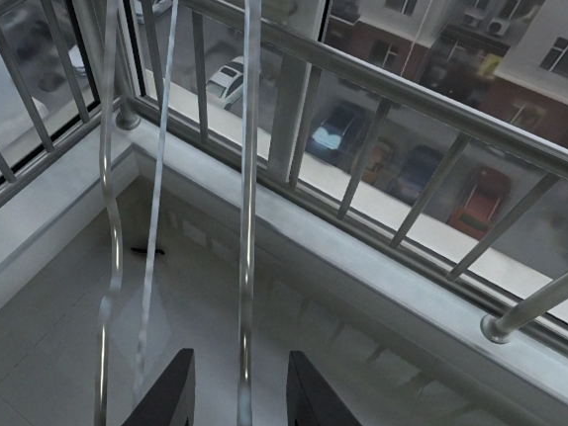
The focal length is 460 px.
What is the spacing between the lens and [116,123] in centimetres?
126.1

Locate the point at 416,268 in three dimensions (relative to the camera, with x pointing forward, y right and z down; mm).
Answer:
(1043, 282, 122)

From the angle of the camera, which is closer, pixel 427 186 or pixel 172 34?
pixel 172 34

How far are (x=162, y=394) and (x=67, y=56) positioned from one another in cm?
105.7

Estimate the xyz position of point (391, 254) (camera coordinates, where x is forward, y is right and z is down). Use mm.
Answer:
(1055, 232, 93)

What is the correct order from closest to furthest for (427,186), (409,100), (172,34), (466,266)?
(172,34) < (409,100) < (427,186) < (466,266)

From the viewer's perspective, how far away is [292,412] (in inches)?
3.89

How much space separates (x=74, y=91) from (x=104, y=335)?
1081 millimetres

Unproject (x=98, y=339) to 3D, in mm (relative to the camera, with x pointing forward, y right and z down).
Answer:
(96, -42, 28)

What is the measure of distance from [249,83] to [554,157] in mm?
692

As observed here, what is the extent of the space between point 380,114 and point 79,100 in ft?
2.321

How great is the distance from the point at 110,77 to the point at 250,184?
0.149ft

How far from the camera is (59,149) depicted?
1.065 m

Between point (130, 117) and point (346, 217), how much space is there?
0.670 m

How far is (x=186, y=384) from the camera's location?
87 mm

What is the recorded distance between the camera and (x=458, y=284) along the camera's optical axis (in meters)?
1.009

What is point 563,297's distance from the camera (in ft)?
2.821

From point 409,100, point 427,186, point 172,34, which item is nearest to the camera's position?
point 172,34

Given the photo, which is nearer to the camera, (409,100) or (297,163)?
(409,100)

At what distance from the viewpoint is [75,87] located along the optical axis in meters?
1.020

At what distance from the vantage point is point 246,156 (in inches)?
3.96

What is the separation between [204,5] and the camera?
0.810m
